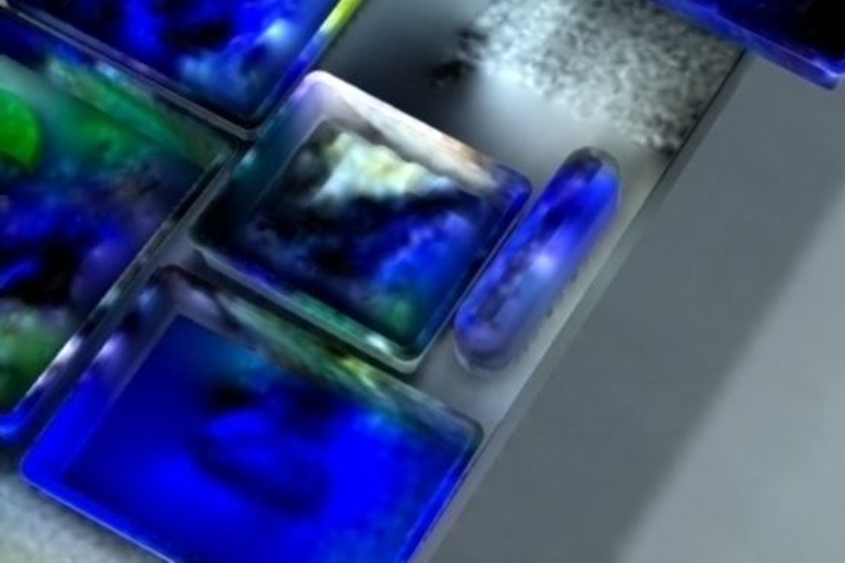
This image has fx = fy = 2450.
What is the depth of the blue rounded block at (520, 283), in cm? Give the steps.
True size: about 9.6 cm
Edges: (463, 365), (611, 155)
Apparent size = sqrt((611 - 463)^2 + (365 - 155)^2) = 257 px
Distance = focal length * true size / apparent size = 2450 * 9.6 / 257 = 91.5 cm
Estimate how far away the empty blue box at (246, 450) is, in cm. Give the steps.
True size: about 13.6 cm
Edges: (87, 368), (420, 541)
Apparent size = sqrt((420 - 87)^2 + (541 - 368)^2) = 375 px
Distance = focal length * true size / apparent size = 2450 * 13.6 / 375 = 88.9 cm
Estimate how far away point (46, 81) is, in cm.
95.4
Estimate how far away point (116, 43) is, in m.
0.959
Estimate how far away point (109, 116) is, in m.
0.944
